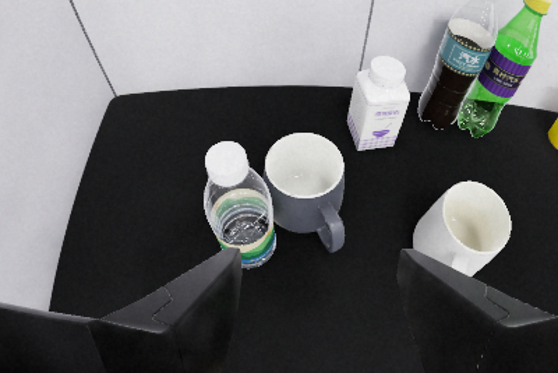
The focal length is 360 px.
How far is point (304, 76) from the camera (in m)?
0.51
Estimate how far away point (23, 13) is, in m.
0.28
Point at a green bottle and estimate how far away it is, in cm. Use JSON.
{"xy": [516, 56], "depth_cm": 33.6}
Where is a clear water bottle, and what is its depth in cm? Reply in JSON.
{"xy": [236, 206], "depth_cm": 27.5}
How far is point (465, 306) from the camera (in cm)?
6.9
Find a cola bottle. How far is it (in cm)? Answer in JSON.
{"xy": [438, 99], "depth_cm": 43.9}
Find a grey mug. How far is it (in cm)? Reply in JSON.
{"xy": [307, 165], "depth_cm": 43.3}
